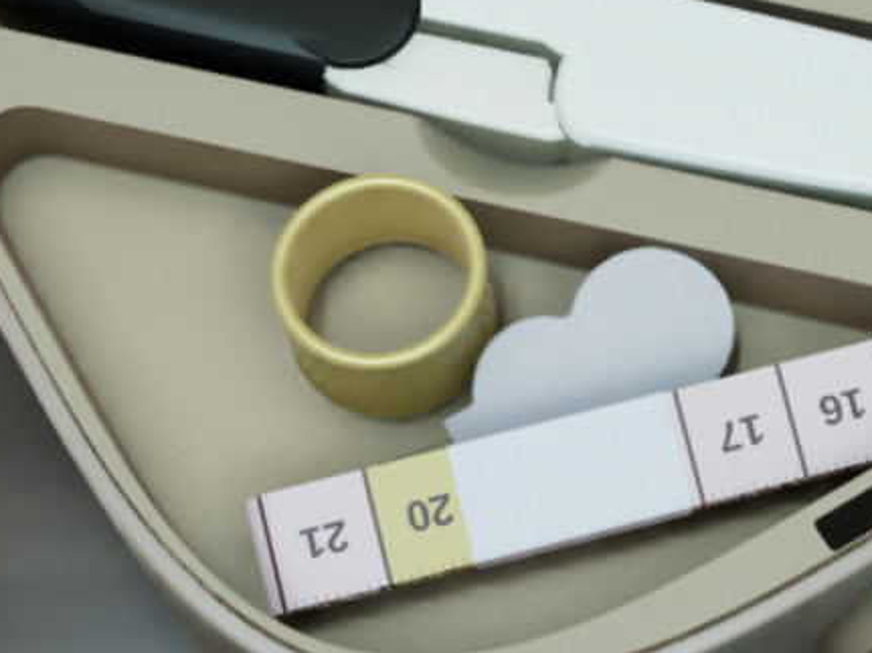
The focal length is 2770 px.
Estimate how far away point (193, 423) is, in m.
0.26
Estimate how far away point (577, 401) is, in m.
0.26
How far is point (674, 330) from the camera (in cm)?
26.0
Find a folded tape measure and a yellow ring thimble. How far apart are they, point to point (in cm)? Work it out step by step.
Folded tape measure: pixel (735, 453), depth ≈ 25.3 cm
Yellow ring thimble: pixel (383, 201), depth ≈ 26.2 cm
Gap in the image plane ≈ 4.1 cm
Depth gap = 26.2 − 25.3 = 0.9 cm
Distance = √(gap in the image plane² + depth gap²) = √(4.1² + 0.9²) = 4.2 cm
